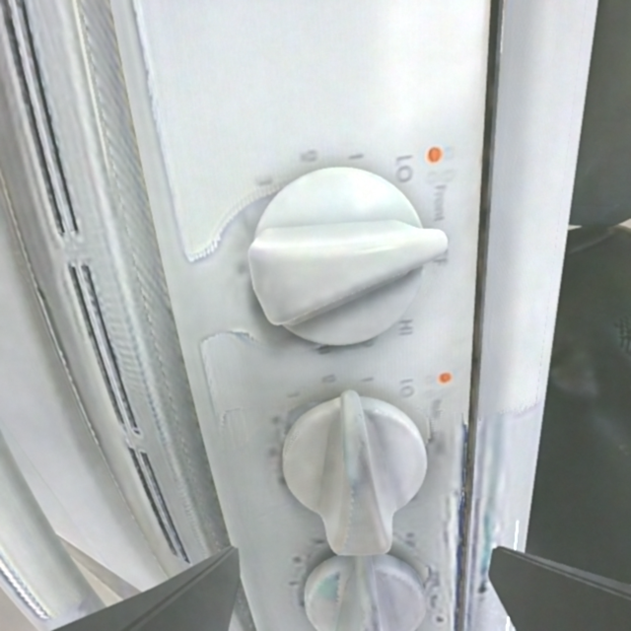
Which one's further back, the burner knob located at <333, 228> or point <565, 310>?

point <565, 310>

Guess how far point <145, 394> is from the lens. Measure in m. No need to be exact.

0.12 m

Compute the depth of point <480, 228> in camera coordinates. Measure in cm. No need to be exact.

9 cm

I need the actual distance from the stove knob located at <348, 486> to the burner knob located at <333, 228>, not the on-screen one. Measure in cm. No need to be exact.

7 cm

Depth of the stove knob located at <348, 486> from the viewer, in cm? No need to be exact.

8 cm

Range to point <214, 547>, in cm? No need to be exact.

15 cm

